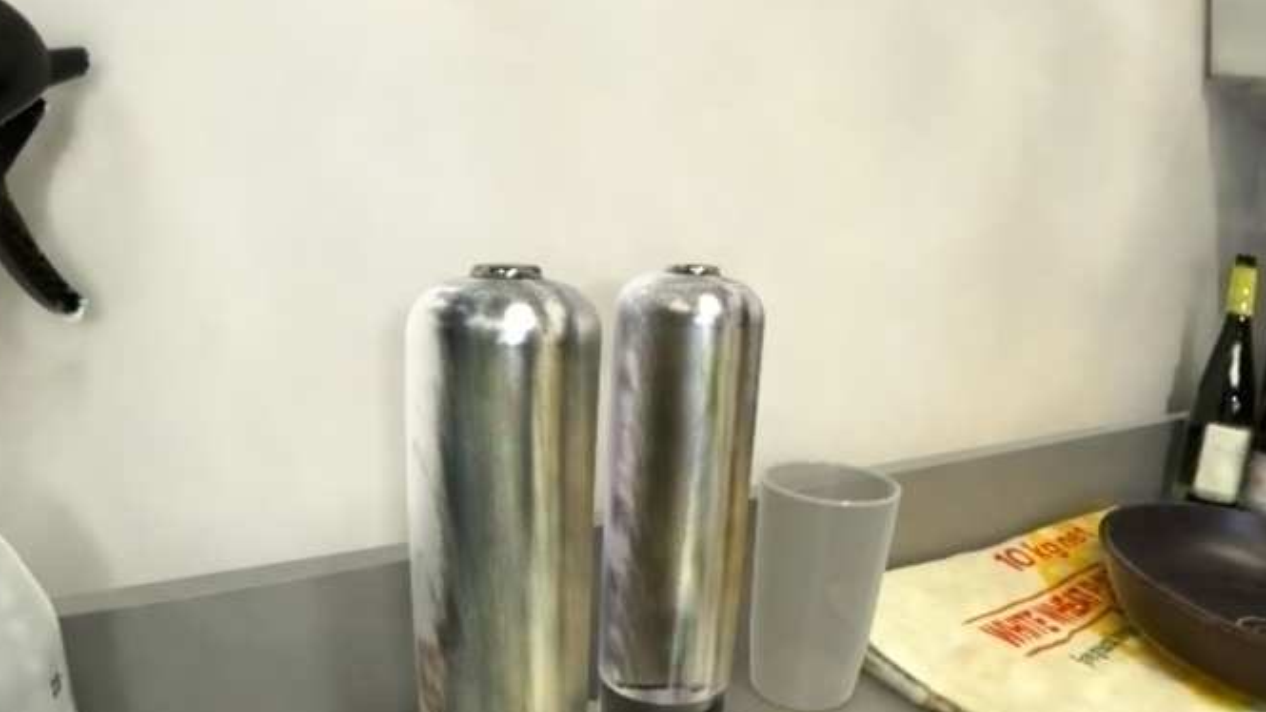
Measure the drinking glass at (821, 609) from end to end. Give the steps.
Actual size ≈ 13.1 cm
Edge pixels: (815, 709), (831, 462)
Size in pixels = √((831 − 815)² + (709 − 462)²) = 248 px
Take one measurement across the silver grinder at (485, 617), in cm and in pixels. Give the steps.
Actual size ≈ 4.8 cm
Edge pixels: (413, 617), (590, 617)
Size in pixels = 590 − 413 = 177 px
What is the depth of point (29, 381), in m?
0.239
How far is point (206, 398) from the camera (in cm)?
28.3
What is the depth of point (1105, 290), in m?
0.672
